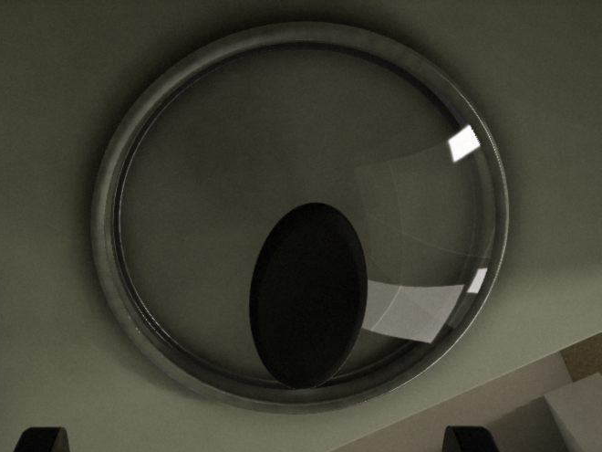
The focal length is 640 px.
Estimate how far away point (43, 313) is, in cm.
25.6
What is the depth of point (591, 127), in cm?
22.8
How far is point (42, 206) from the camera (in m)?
0.238
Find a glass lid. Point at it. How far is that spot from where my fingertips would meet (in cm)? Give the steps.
Where the fingertips would meet: pixel (255, 446), depth ≈ 12.0 cm
Glass lid: pixel (341, 262), depth ≈ 18.6 cm
Forward = object depth − fingertip depth = 18.6 − 12.0 = 6.6 cm
Right of the fingertips ≈ 2.5 cm
Down from the fingertips ≈ -3.4 cm
Distance = √(forward² + right² + down²) = √(6.6² + 2.5² + (-3.4)²) = 7.8 cm
